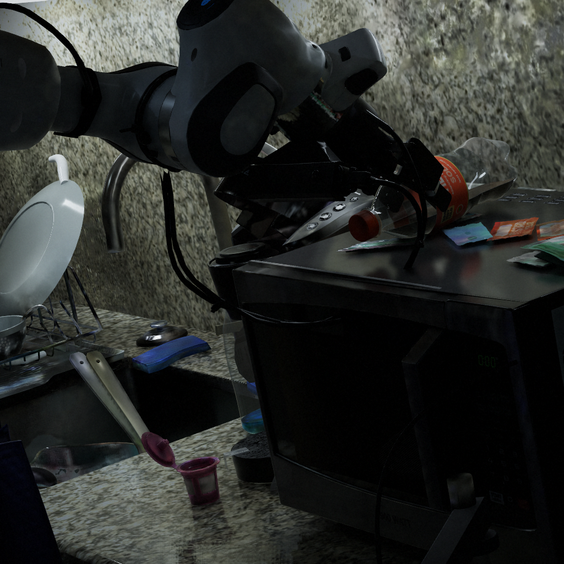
How far does the point at 424,164 lie from the point of view of this shot in metres? Just the number. Answer: 2.10
In terms of distance to the camera, which is greater: the spatula near 85,370 or the sachet near 369,244? Answer: spatula
How far away from the viewer does the point at 424,527 sit in metres? Just the number. Answer: 2.03
